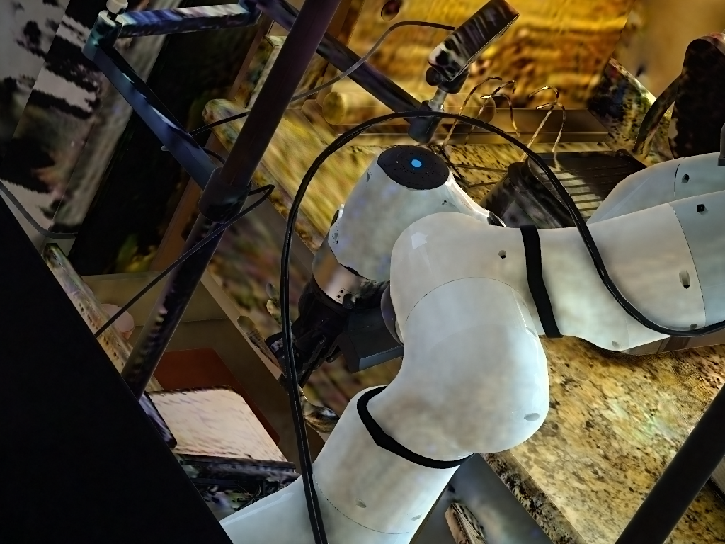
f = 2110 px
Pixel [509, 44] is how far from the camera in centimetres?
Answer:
From the lens, pixel [509, 44] is about 277 cm away.
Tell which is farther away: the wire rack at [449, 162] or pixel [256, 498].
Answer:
Of the wire rack at [449, 162] and pixel [256, 498], the one farther from the camera is the wire rack at [449, 162].
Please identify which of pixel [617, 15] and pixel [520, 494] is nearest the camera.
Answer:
In this photo, of pixel [617, 15] and pixel [520, 494], the one closer to the camera is pixel [520, 494].
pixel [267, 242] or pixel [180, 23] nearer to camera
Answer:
Comparing how far pixel [267, 242] and pixel [180, 23] are from the camera, the nearer is pixel [180, 23].
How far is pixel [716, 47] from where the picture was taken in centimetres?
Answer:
In camera coordinates, pixel [716, 47] has a depth of 259 cm.
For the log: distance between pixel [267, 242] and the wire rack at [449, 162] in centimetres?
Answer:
The direct distance between pixel [267, 242] and the wire rack at [449, 162] works out to 28 cm.
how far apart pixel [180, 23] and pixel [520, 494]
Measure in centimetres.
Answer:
The Euclidean distance from pixel [180, 23] to pixel [520, 494] measures 60 cm.
